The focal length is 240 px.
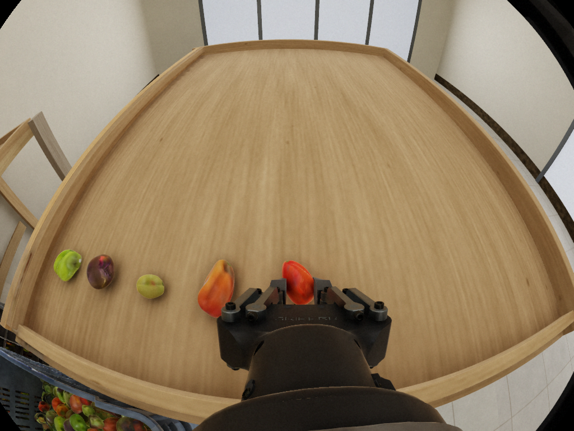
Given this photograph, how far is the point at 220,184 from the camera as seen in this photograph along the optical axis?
33.6cm

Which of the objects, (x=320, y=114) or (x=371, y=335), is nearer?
(x=371, y=335)

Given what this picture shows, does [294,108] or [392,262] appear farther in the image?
[294,108]

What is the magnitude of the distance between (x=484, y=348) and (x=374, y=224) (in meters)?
0.220

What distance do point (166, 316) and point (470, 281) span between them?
14.55 inches

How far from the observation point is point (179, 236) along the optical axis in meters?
0.281

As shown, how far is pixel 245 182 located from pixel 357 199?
162mm

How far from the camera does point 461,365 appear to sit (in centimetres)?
17.2

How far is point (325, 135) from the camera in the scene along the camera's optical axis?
1.358ft

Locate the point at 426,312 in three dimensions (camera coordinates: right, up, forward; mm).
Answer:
(156, -109, 216)

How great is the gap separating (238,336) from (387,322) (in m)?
0.074

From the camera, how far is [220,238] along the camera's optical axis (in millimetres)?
280

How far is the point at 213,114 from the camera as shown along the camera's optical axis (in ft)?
1.561

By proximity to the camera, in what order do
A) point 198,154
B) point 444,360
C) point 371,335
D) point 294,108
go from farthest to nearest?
point 294,108 → point 198,154 → point 444,360 → point 371,335

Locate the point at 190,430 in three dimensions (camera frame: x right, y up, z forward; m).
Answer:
(-0.121, -0.267, 0.189)

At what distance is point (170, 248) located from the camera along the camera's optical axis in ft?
0.883

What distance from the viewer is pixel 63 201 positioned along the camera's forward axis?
0.895 ft
